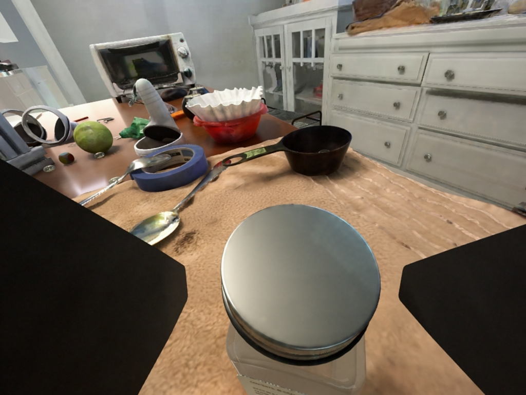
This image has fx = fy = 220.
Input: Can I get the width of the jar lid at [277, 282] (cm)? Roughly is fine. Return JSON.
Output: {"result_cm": 4}
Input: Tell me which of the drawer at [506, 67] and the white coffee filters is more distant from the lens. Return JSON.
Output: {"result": "drawer"}
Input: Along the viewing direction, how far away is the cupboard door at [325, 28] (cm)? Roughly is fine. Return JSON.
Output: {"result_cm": 158}
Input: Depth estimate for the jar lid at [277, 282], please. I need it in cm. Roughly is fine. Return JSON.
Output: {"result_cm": 6}
